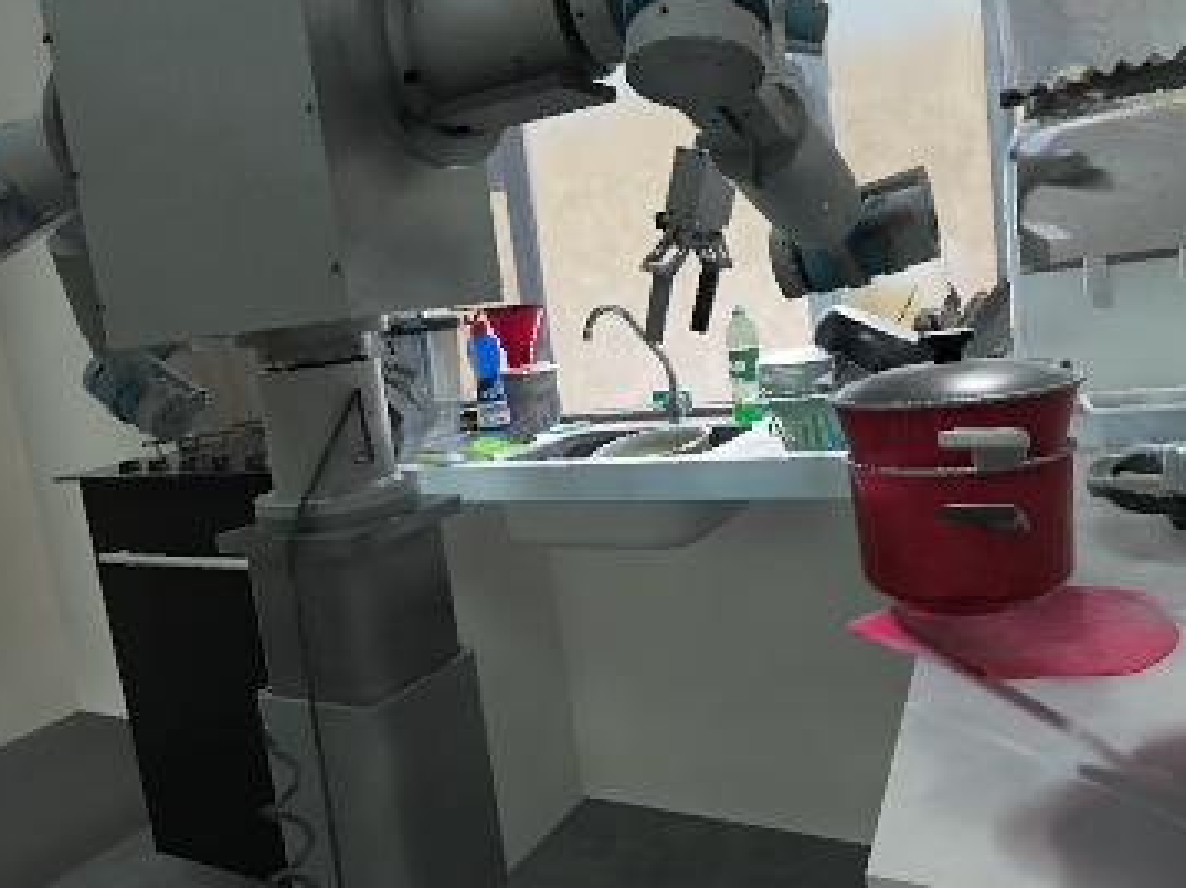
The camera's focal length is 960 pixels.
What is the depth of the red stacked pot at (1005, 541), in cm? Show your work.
Actual span ≈ 15.3 cm
Opposite edges: (855, 513), (1073, 475)
Span in pixels = √((1073 − 855)² + (513 − 475)²) = 221 px
Distance = focal length × actual span / span in pixels = 960 × 15.3 / 221 = 66.5 cm
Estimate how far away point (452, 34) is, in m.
0.62
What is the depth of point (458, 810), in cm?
82.9
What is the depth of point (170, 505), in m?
1.93
